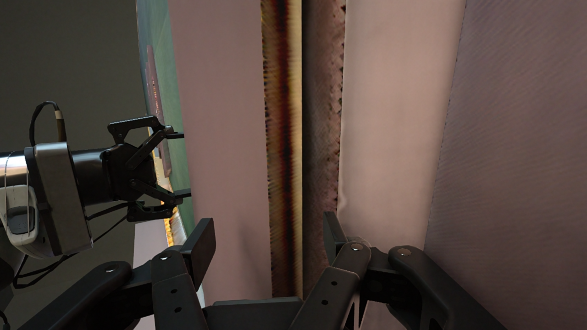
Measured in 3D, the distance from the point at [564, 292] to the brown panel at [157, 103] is 48.2 in.
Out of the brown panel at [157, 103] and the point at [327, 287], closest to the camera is the point at [327, 287].
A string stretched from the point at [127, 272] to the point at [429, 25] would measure 6.4 in.
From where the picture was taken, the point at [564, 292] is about 2.9 in away.
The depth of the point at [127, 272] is 4.0 in.
